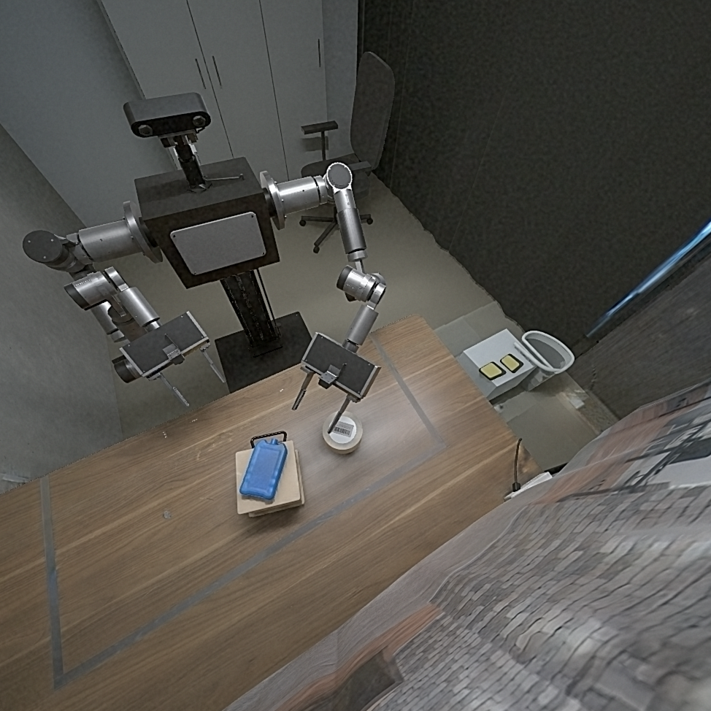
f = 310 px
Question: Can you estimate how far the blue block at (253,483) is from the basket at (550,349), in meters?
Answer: 1.84 m

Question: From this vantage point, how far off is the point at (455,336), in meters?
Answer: 2.21 m

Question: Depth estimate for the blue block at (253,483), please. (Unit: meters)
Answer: 0.76 m

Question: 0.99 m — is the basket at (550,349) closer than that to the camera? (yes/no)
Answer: no

